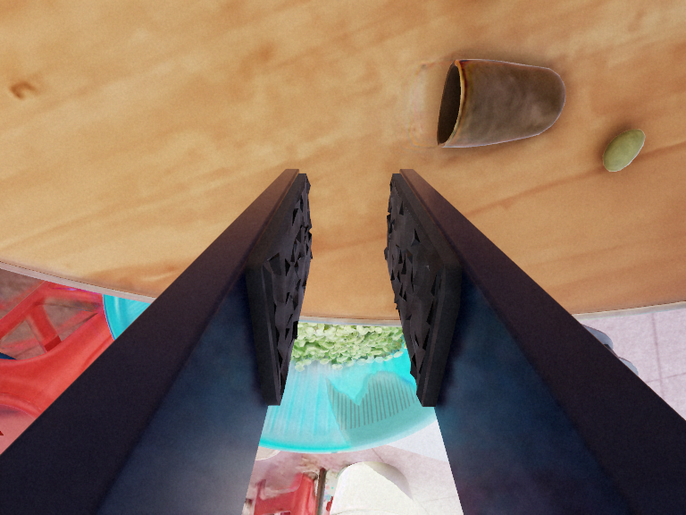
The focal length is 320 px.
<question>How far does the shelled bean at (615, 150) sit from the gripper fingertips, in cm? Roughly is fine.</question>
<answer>9 centimetres</answer>
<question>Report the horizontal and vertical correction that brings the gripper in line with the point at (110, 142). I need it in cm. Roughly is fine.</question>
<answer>left by 9 centimetres and up by 1 centimetre</answer>
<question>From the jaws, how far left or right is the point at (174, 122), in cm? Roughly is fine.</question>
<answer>left by 6 centimetres</answer>
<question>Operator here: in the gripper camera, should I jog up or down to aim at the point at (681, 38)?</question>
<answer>up</answer>
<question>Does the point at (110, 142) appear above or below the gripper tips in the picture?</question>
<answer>above</answer>
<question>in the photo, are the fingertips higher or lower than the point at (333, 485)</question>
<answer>higher</answer>
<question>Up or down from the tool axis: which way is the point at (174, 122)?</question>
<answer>up</answer>
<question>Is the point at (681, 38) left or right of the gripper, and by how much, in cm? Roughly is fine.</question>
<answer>right by 10 centimetres</answer>
